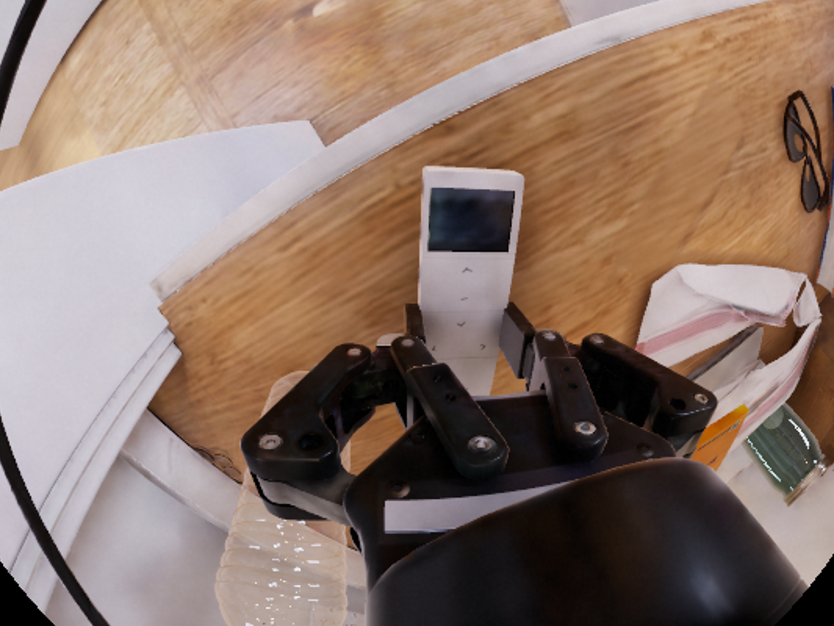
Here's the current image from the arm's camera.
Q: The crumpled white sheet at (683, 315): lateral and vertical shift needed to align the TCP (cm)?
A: right by 17.9, then down by 2.0
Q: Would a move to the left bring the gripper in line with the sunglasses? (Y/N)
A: N
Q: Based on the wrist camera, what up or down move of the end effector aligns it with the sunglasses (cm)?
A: up by 9.2
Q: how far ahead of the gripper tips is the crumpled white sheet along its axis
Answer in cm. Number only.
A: 2.3
